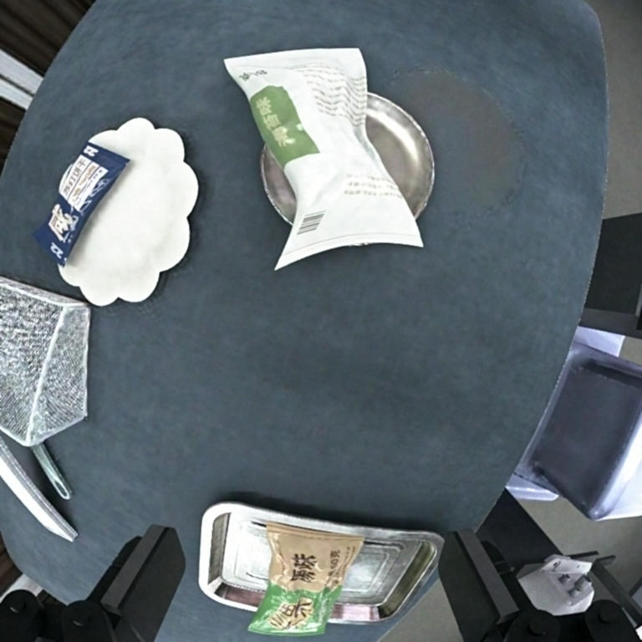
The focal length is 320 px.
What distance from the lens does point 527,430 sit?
0.262 meters

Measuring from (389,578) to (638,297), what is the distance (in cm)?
44.3

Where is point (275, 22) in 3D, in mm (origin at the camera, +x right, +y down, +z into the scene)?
(-44, -288, 215)

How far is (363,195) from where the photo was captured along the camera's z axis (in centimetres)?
18.5

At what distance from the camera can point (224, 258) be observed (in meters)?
0.242

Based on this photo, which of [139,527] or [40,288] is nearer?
[40,288]

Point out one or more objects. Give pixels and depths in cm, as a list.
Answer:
- beige-green snack bag (297, 572): 23.9 cm
- blue snack bag (65, 228): 21.0 cm
- white bag (291, 100): 17.8 cm
- grey-green utensil (50, 466): 25.3 cm
- long white bar (19, 481): 20.7 cm
- white wire mesh basket (36, 295): 21.6 cm

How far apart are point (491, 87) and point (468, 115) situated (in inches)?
2.09

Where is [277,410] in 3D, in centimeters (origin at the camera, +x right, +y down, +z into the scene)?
(-3.5, 7.4, 25.7)

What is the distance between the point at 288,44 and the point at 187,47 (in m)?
0.103

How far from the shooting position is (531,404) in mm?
258

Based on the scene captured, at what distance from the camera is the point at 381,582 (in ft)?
0.923

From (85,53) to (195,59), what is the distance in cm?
17.2

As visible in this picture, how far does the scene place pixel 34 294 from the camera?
8.52 inches

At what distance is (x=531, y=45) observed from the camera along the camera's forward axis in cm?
21.3

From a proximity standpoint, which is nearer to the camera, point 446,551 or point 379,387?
point 446,551

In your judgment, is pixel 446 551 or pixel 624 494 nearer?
pixel 446 551

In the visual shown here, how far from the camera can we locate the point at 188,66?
0.220 metres
